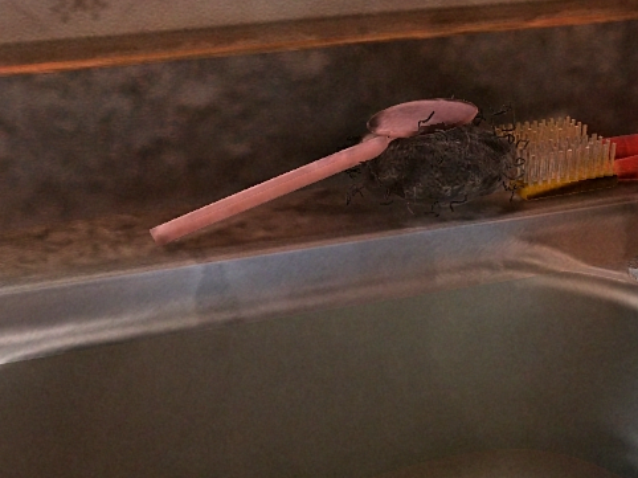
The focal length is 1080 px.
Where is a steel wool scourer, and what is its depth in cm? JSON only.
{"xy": [470, 159], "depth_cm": 57.2}
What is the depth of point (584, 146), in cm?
63.6
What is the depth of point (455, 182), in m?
0.579
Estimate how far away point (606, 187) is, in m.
0.637
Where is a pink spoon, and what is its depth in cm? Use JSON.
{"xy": [395, 122], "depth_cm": 59.0}
